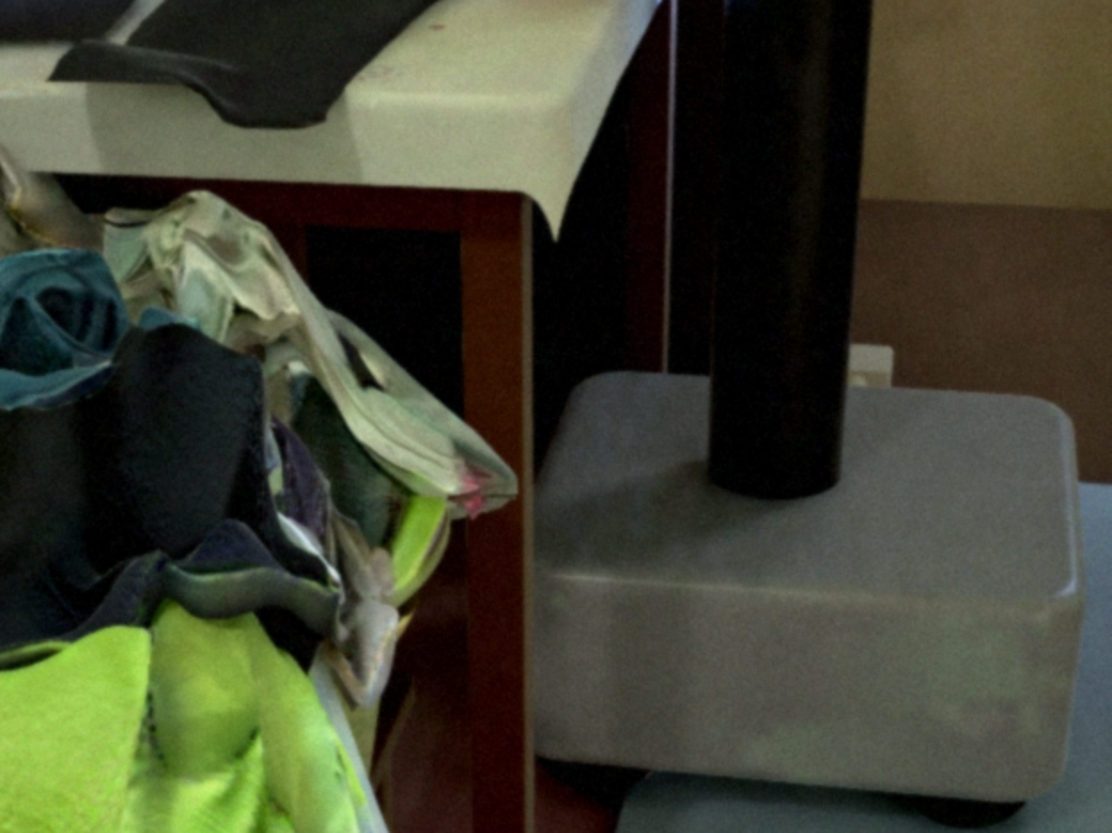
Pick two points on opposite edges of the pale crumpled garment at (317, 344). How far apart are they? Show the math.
Real span ≈ 34.7 cm
Edges: (114, 207), (517, 480)
Span in pixels = √((517 - 114)² + (480 - 207)²) = 487 px
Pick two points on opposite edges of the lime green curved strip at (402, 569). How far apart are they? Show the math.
Real span ≈ 3.5 cm
Edges: (380, 552), (422, 584)
Span in pixels = √((422 - 380)² + (584 - 552)²) = 53 px
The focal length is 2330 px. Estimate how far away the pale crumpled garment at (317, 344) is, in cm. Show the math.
Distance from the camera = focal length · real span / span in pixels = 2330 · 34.7 / 487 = 166.0 cm
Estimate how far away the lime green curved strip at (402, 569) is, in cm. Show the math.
Distance from the camera = focal length · real span / span in pixels = 2330 · 3.5 / 53 = 153.9 cm
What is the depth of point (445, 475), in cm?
156.8
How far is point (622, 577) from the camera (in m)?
2.08
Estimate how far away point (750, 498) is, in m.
2.21
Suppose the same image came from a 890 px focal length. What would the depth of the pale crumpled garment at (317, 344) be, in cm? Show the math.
Distance from the camera = focal length · real span / span in pixels = 890 · 34.7 / 487 = 63.4 cm
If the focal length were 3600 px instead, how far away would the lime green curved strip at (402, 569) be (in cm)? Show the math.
Distance from the camera = focal length · real span / span in pixels = 3600 · 3.5 / 53 = 237.7 cm
